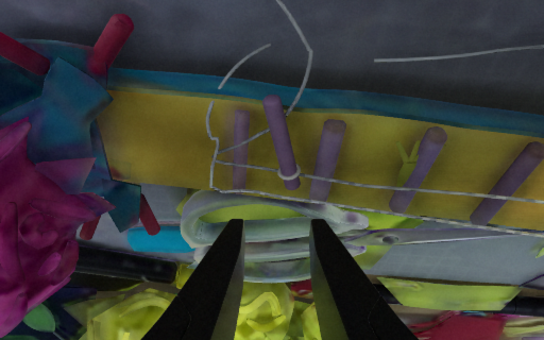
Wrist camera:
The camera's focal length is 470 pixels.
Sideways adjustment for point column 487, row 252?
right: 118 mm

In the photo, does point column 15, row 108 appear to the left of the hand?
yes

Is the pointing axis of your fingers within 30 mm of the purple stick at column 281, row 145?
yes

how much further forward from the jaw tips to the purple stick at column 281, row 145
~23 mm

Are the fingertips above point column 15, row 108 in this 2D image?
no

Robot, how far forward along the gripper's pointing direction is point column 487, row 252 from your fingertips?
~66 mm

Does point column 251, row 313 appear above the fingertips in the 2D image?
no

